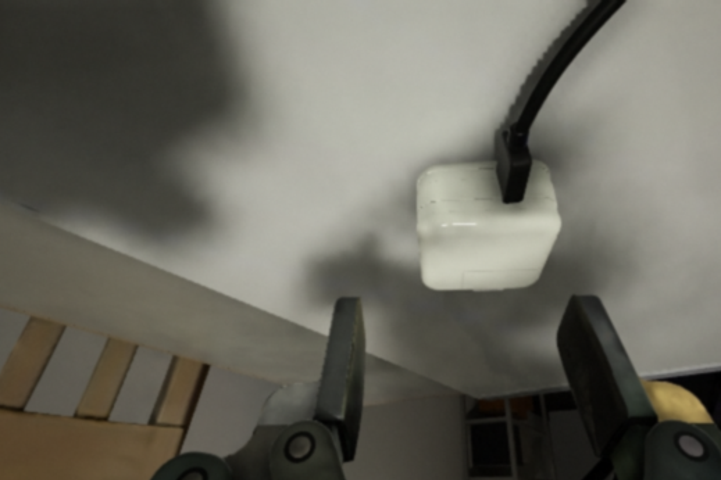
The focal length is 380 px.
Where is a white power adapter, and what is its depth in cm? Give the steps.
Position in the image: (479, 240)
Edge pixels: (416, 227), (560, 224)
Apparent size = sqrt((560 - 416)^2 + (227 - 224)^2) = 144 px
True size ≈ 4.3 cm
Distance = focal length * true size / apparent size = 380 * 4.3 / 144 = 11.3 cm
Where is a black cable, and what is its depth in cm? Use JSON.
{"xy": [554, 67], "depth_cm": 8.5}
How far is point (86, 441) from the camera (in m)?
0.356
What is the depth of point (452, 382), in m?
0.365
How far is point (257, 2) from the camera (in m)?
0.087
